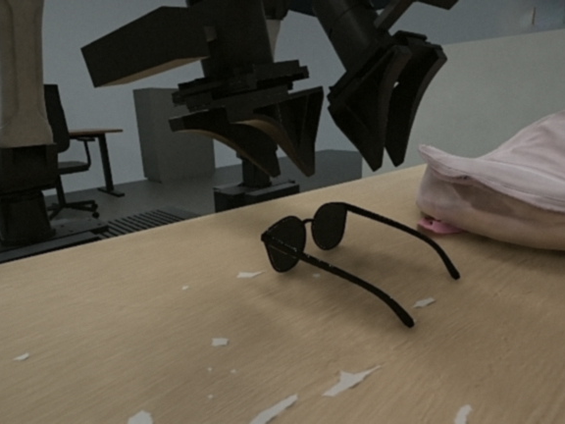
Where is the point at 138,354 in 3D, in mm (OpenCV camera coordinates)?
(-102, 102, 252)

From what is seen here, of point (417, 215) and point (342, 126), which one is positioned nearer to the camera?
point (342, 126)

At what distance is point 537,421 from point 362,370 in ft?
0.310

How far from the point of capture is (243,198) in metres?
0.746

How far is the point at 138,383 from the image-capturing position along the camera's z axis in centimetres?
22.6

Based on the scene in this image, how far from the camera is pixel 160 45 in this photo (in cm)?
18.8

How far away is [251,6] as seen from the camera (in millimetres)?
253

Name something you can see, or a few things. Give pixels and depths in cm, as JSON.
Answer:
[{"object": "dark glasses", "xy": [282, 237], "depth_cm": 36.9}]

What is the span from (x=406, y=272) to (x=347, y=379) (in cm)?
17.3

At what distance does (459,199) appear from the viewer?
44.9cm

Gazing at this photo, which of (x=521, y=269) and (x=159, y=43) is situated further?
(x=521, y=269)

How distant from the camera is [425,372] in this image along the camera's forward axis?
0.229 m

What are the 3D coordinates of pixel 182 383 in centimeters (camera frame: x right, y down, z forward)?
(-6.3, 10.9, 22.5)

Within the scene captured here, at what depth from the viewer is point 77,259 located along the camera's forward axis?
0.420 metres

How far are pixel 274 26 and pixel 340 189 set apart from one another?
336 millimetres

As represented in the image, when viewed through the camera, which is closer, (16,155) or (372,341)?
(372,341)

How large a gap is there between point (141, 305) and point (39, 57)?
32.1cm

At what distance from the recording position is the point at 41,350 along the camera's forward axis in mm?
259
